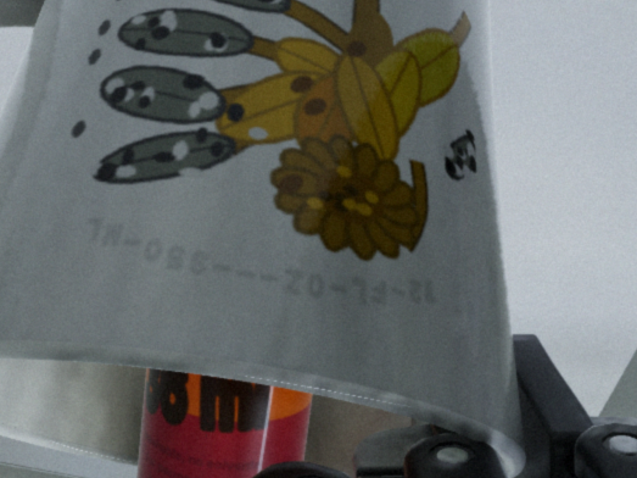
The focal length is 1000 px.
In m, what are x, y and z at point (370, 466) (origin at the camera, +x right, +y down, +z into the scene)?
(0.007, 0.030, 0.134)

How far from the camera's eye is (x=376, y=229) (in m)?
0.124

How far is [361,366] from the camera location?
0.115 m

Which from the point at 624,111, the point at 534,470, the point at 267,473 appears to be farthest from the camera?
the point at 624,111

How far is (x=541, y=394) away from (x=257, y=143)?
0.057 m

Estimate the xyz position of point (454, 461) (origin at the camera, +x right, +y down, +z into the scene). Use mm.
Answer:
(17, 27, 123)

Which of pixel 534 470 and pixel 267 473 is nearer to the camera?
pixel 267 473

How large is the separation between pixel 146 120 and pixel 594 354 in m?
0.664

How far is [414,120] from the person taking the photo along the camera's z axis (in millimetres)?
136

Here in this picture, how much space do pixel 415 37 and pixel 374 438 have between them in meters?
0.057

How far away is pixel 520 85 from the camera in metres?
0.328

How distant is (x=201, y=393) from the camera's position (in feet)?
0.525

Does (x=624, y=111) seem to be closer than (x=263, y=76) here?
No

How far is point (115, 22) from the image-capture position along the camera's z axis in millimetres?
137

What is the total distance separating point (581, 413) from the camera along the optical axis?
5.53 inches

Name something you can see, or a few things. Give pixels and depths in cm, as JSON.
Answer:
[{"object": "white mug", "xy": [314, 165], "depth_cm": 12.4}]

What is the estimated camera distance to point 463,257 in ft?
0.438

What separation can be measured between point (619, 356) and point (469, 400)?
0.655m
